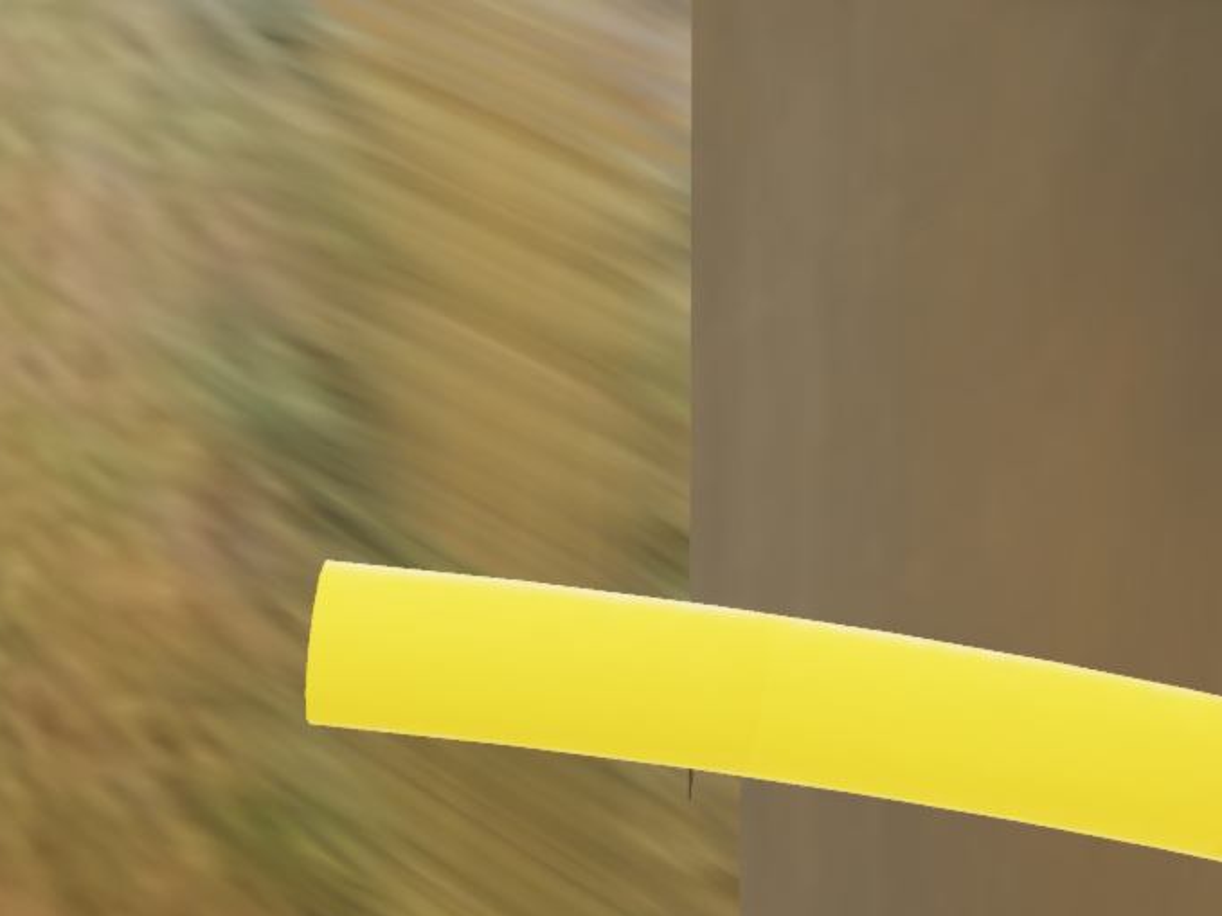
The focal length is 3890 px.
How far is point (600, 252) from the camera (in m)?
0.72
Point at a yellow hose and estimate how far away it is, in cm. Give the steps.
Pixel: (720, 668)
Edges: (760, 778), (785, 617)
Apparent size = sqrt((785 - 760)**2 + (778 - 617)**2) = 163 px
Physical size ~ 1.8 cm
Depth = focal length * physical size / apparent size = 3890 * 1.8 / 163 = 43.0 cm
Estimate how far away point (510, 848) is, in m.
0.77
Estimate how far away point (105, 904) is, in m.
0.78
